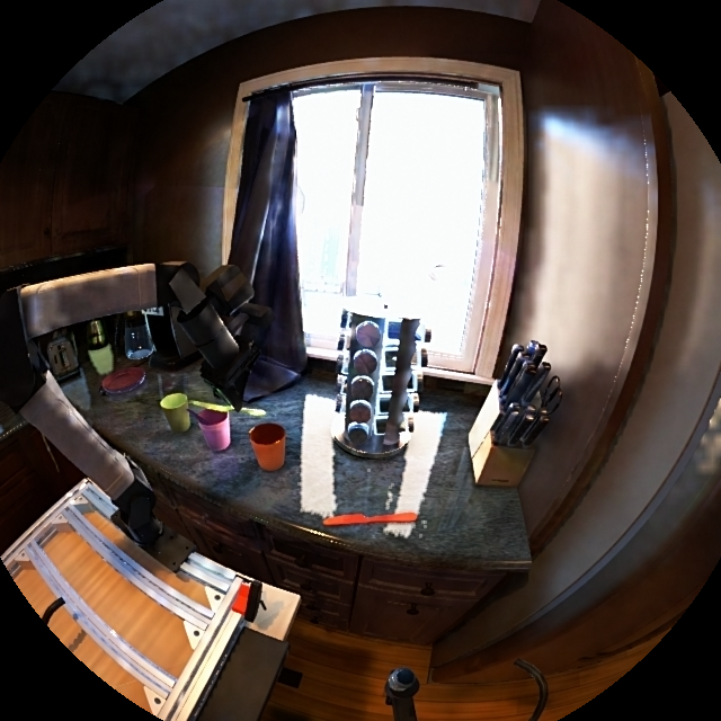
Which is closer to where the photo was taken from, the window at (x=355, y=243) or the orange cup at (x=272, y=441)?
the orange cup
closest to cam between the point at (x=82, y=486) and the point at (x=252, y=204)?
the point at (x=82, y=486)
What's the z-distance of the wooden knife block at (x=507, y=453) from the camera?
about 50.0 centimetres
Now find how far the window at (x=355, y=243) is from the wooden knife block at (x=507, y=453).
about 75.8 centimetres
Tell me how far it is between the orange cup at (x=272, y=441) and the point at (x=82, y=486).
about 50.5 centimetres
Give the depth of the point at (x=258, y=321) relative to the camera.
about 44.3 centimetres
